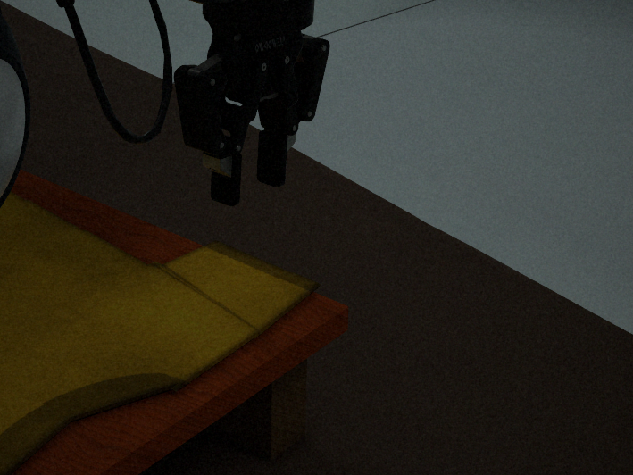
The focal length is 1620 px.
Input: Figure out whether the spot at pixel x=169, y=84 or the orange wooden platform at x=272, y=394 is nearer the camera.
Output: spot at pixel x=169, y=84
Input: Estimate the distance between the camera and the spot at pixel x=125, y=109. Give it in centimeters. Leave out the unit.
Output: 167.6
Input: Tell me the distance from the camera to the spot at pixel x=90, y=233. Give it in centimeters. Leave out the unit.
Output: 121.6
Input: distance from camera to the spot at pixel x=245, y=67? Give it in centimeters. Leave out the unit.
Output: 107.7
